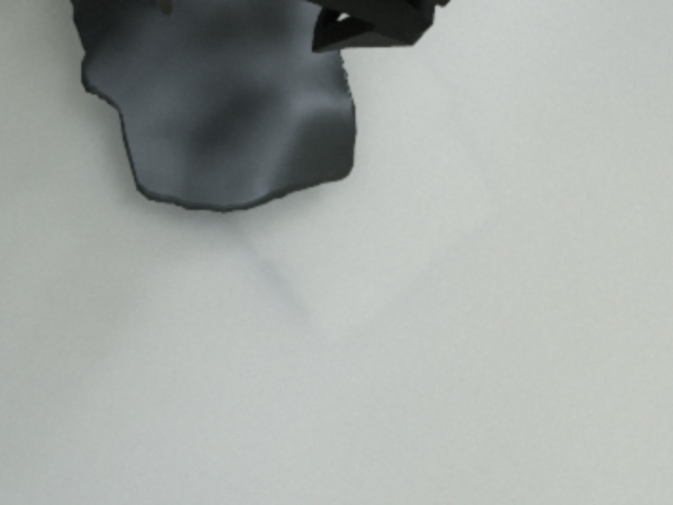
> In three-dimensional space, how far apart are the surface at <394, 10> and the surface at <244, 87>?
~4.5 inches
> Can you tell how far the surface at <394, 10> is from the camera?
~10.5 inches
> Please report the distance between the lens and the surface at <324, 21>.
~13.1 inches
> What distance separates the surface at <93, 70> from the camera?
~13.1 inches
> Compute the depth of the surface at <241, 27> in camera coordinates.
~14.4 inches
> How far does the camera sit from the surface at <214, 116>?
~13.9 inches
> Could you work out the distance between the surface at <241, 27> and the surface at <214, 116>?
~1.9 inches
